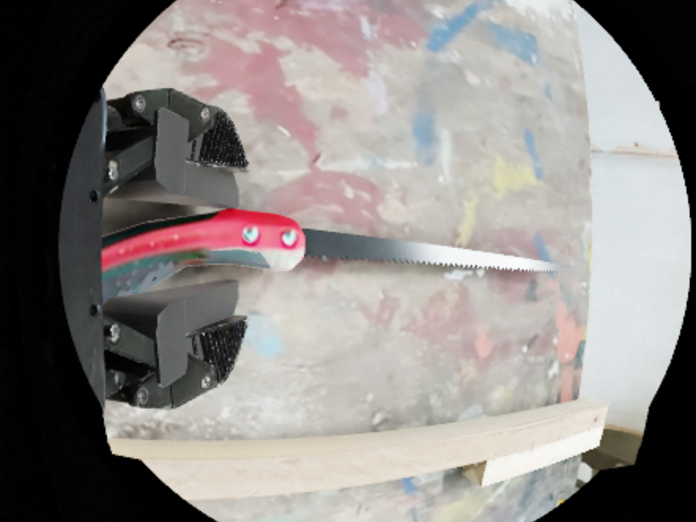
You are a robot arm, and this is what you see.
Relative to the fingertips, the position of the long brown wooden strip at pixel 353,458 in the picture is lower.
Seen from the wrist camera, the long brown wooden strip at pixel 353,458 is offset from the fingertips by 56 millimetres to the right.
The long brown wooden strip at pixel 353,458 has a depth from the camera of 239 millimetres.
